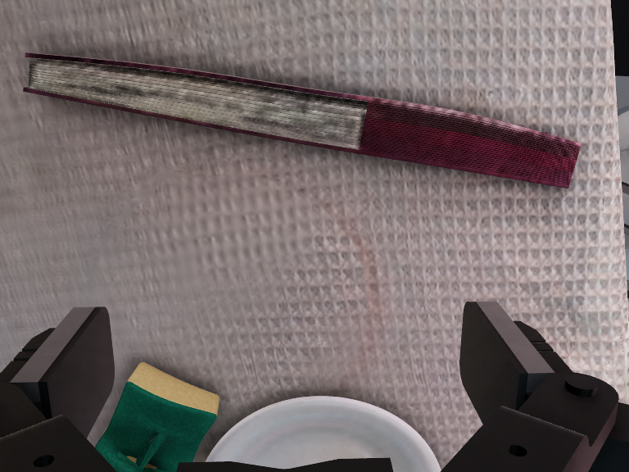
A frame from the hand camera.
Operator: Please report the distance between the lens and point (520, 162).
A. 74.2 cm
B. 26.3 cm
C. 52.5 cm
D. 37.1 cm
Robot: D
Operator: What's the depth of point (364, 356) in this frame?
A. 41.5 cm
B. 295.7 cm
C. 79.8 cm
D. 153.6 cm
Robot: A
Operator: How far does the camera sit from point (287, 256)?
A. 62.5 cm
B. 24.8 cm
C. 99.2 cm
D. 39.4 cm
Robot: D
Operator: Can you tell me which is farther away, point (52, 212) or point (561, 404)?
A. point (52, 212)
B. point (561, 404)
Robot: A
Operator: What's the distance from my viewpoint to point (21, 451)?
A. 3.7 cm
B. 8.1 cm
C. 5.5 cm
D. 12.0 cm
Robot: B
Operator: Report the point-to-point distance between point (561, 404) and point (287, 256).
A. 29.9 cm
B. 54.8 cm
C. 100.4 cm
Robot: A
